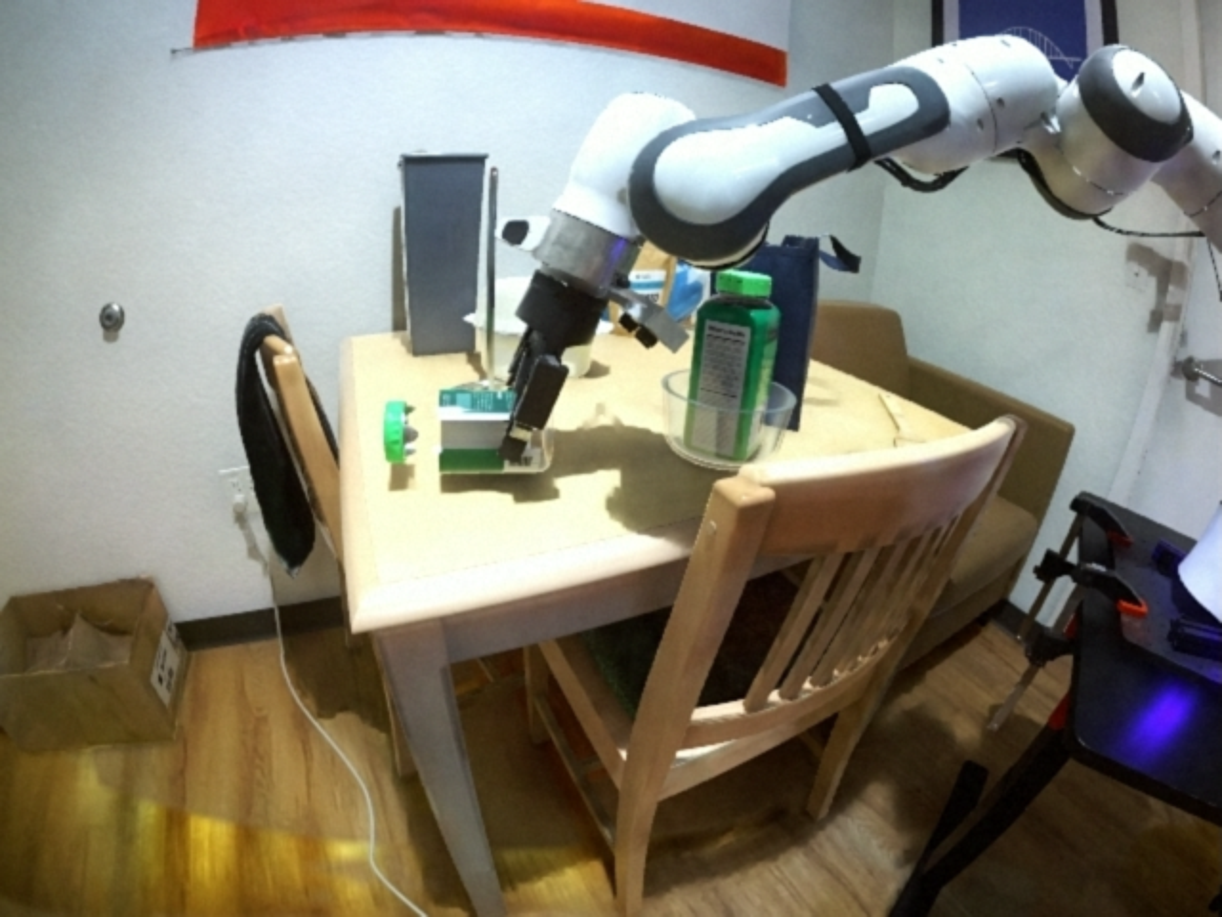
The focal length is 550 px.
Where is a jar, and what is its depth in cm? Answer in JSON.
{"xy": [432, 430], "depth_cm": 47.0}
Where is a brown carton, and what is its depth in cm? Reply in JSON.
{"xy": [92, 682], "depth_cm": 74.3}
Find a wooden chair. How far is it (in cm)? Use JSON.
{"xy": [699, 711], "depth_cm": 53.7}
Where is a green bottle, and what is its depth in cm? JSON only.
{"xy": [720, 375], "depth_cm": 54.9}
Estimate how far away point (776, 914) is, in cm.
72.3
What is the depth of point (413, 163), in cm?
77.0
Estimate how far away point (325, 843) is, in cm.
78.2
